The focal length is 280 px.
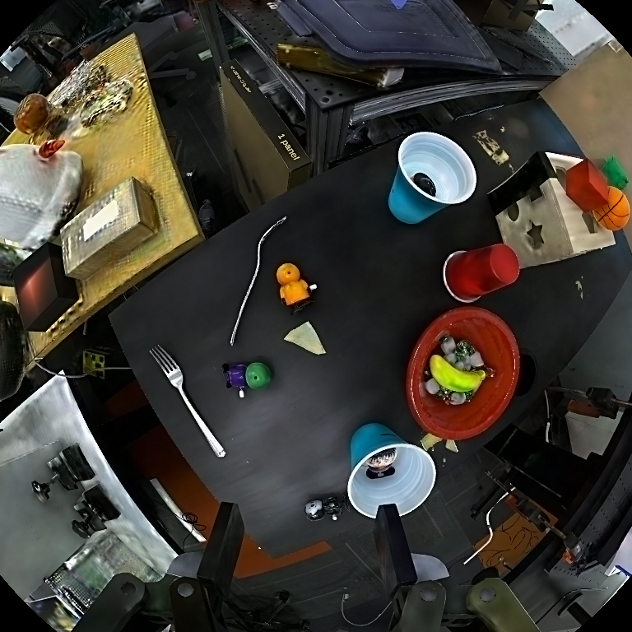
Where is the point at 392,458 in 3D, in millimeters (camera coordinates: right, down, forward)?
(89, 166, 291)

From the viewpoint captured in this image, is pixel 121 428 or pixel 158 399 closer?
pixel 158 399

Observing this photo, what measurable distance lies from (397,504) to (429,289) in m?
0.284

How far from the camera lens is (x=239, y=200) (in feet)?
3.654

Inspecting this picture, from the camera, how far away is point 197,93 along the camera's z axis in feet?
3.699

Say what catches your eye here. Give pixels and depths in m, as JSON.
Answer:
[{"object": "orange toy", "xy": [290, 287], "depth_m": 0.346}, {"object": "small silver box", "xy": [81, 239], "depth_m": 0.298}, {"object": "red bowl", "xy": [500, 349], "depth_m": 0.337}, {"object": "wooden toy box", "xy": [539, 240], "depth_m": 0.309}, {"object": "fork", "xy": [177, 375], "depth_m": 0.362}, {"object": "red cup", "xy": [481, 278], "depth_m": 0.300}]

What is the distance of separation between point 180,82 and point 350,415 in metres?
1.907

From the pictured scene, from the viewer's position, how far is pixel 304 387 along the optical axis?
1.203ft

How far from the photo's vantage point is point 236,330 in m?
0.368

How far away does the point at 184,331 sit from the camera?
14.45 inches

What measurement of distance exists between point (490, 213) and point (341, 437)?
42.0cm

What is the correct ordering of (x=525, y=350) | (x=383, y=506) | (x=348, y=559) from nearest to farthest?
(x=383, y=506), (x=525, y=350), (x=348, y=559)

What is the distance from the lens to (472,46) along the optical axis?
0.901 ft

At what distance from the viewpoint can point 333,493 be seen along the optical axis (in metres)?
0.361

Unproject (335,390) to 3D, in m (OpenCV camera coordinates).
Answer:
(0.026, 0.100, 0.367)

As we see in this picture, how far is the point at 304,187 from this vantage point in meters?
0.377

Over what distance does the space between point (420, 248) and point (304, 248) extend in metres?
0.165

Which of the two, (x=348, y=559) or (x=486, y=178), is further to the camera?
(x=348, y=559)
